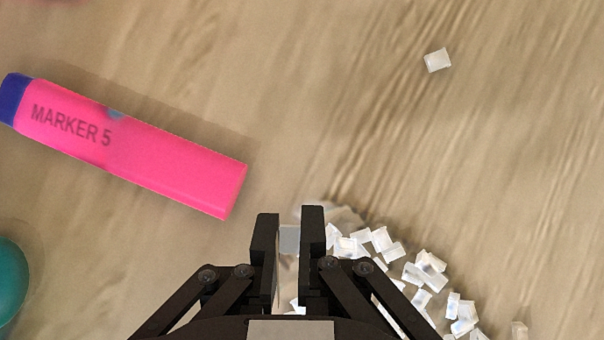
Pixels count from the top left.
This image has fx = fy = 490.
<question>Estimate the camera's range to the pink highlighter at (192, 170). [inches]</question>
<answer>8.1 inches.</answer>
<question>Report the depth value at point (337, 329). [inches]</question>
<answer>4.5 inches.</answer>
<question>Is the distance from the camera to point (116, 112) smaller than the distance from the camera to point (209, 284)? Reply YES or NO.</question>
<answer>NO.</answer>
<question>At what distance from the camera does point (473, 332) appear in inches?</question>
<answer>8.2 inches.</answer>
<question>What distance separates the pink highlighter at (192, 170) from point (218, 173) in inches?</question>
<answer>0.4 inches.</answer>
